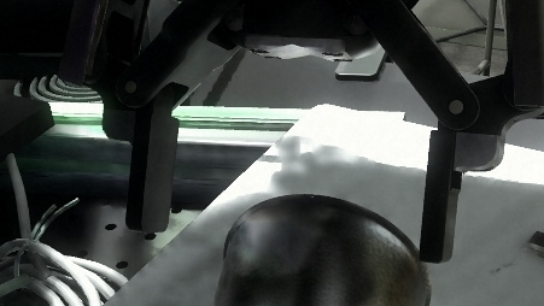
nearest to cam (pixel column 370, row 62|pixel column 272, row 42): Pixel column 272, row 42.
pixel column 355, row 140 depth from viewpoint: 47.5 centimeters.
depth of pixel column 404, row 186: 43.9 centimeters.
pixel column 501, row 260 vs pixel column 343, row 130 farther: Pixel column 343, row 130.
